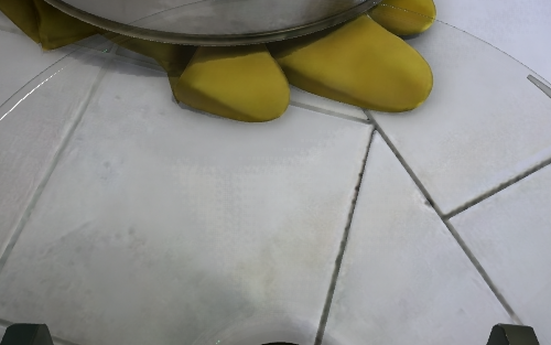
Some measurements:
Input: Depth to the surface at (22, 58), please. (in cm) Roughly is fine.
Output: 25 cm
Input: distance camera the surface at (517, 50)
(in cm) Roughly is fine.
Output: 25 cm
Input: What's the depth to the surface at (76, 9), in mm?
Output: 222 mm
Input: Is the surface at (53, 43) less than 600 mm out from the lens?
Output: yes
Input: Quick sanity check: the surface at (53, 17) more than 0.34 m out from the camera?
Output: no
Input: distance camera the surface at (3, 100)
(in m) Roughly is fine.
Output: 0.24 m
